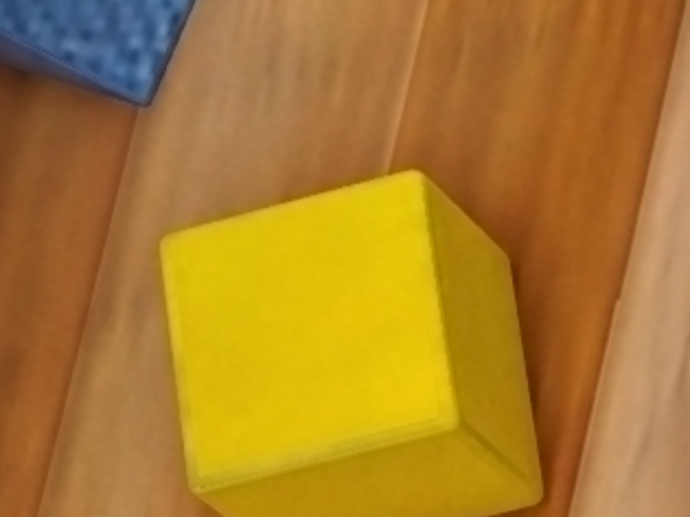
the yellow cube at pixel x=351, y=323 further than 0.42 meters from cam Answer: Yes.
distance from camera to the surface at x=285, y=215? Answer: Maybe 0.56 meters.
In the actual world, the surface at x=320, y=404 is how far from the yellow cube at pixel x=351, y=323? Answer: Roughly 0.01 meters.
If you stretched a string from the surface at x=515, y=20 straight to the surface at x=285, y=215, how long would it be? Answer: Approximately 0.04 meters.
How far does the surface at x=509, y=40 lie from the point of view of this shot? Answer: 0.59 meters from the camera.
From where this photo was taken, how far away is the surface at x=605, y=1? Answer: It's about 0.59 meters away.
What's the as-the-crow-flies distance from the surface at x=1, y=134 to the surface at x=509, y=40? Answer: Around 0.06 meters, point to point.
